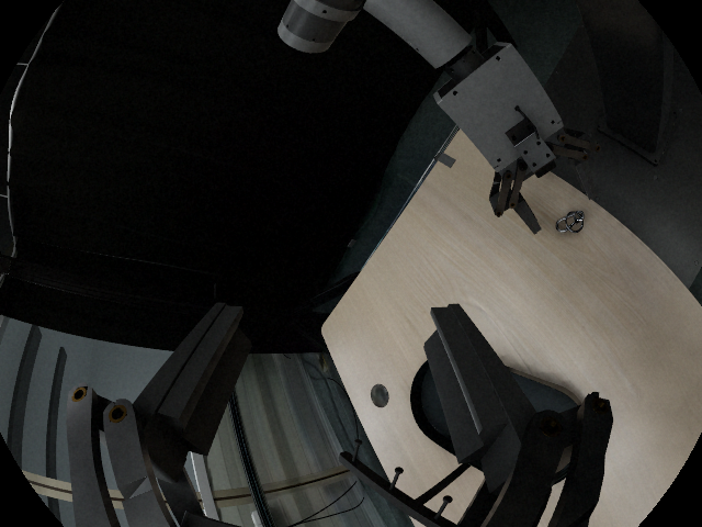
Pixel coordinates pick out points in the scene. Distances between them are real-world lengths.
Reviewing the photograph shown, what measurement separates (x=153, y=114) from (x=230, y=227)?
0.684 m

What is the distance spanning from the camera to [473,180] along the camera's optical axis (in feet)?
1.389

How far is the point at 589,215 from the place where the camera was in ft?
0.854

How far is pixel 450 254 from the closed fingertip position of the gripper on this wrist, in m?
0.372

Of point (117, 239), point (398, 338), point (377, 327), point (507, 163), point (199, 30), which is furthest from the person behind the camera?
point (117, 239)

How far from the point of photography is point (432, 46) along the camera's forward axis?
15.8 centimetres

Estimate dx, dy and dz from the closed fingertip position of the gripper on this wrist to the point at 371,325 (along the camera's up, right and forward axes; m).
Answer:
(-0.109, 0.049, 0.442)

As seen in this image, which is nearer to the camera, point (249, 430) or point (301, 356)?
point (249, 430)

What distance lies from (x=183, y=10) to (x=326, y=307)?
189.6cm

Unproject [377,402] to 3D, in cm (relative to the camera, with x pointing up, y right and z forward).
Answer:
(-28.3, 5.5, 49.5)

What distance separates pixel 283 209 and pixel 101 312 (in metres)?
1.122

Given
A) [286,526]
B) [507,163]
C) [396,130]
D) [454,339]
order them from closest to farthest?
1. [454,339]
2. [507,163]
3. [286,526]
4. [396,130]

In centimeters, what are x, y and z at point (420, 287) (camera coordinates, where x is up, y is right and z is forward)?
(-4.3, 12.7, 47.8)

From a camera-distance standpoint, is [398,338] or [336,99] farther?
[336,99]

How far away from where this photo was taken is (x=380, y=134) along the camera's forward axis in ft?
4.639

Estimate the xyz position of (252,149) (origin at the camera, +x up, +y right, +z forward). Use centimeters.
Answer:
(51.8, -44.8, 109.4)

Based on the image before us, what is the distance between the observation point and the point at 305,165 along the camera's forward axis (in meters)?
1.256

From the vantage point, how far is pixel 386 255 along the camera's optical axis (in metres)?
0.561

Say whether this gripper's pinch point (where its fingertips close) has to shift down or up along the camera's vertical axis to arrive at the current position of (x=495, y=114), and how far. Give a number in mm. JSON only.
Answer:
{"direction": "up", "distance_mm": 153}

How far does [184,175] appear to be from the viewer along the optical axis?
0.988 metres

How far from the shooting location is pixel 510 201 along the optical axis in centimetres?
25.2

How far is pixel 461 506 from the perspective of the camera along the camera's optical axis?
294mm

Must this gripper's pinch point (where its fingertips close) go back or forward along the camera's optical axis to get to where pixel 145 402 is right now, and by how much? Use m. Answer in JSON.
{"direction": "back", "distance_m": 0.065}

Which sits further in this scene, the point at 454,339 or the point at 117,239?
the point at 117,239

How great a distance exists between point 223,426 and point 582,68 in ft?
6.282

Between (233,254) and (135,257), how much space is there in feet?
1.822

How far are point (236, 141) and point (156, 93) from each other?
44.9 centimetres
